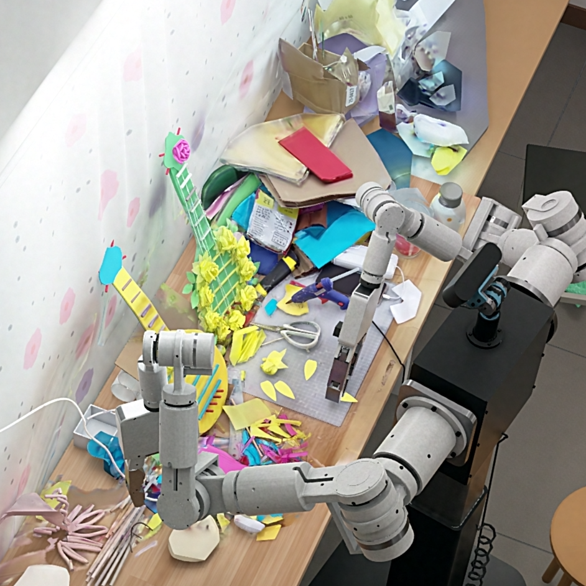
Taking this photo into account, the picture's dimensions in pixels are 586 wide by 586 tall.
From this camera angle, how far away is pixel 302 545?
4.145 m

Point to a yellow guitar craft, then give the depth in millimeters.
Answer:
(114, 272), 4109 millimeters

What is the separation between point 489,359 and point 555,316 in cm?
23.3

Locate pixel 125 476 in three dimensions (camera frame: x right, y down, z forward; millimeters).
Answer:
(-333, 365, 3876)

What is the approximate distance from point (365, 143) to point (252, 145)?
285 millimetres

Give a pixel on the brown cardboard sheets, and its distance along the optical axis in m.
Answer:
[344, 143], 4.793 m

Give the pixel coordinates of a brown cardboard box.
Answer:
(316, 72)

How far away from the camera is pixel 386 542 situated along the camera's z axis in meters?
3.604

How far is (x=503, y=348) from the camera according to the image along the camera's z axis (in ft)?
12.365

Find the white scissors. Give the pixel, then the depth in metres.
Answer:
[273, 328], 4.516 metres

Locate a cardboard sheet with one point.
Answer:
(288, 204)

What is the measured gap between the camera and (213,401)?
4.325 metres

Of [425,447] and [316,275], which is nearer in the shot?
[425,447]

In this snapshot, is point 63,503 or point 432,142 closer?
point 63,503

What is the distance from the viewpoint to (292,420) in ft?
14.293

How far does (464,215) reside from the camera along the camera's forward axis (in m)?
4.685

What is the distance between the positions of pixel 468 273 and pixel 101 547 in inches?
40.71

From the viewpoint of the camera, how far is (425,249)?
4.328m

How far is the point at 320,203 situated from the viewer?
4.610m

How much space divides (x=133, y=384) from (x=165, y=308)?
0.191m

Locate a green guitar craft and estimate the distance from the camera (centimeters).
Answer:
[218,312], 446.0 centimeters

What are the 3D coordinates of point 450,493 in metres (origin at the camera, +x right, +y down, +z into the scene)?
(0.330, 0.422, 4.085)

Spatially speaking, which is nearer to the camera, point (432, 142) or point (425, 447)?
point (425, 447)
